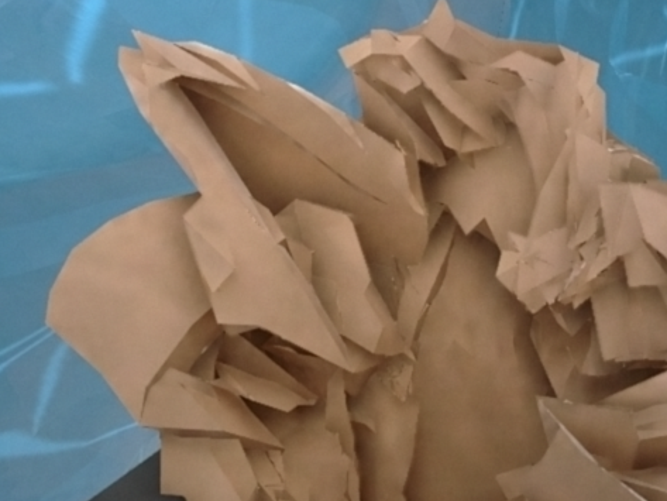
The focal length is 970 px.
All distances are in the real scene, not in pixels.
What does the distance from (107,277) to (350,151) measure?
2.4 centimetres

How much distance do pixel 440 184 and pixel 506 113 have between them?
1.1cm

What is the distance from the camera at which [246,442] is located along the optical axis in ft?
0.31

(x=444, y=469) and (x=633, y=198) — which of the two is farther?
(x=444, y=469)

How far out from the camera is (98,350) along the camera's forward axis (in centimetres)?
8.6

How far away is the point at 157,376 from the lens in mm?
88

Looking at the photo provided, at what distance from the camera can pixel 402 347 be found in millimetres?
98

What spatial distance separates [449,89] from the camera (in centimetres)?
8.7

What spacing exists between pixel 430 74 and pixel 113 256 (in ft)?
0.11

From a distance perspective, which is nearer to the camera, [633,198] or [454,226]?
[633,198]

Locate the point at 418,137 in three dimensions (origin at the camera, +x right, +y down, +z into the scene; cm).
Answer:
(0.8, -1.1, 9.0)

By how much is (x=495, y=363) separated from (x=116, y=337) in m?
0.04

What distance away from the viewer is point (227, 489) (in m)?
0.09

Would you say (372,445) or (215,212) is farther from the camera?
(372,445)

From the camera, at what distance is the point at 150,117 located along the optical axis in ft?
0.26

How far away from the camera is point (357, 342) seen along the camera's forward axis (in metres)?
0.09

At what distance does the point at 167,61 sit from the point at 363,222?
25 mm

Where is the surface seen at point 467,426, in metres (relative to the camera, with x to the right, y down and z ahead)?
(0.014, 0.019, 0.104)

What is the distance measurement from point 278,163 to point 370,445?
0.103 feet

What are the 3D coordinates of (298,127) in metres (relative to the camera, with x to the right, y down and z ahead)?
(-0.003, -0.011, 0.088)

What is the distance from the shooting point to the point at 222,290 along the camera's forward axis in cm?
8.3
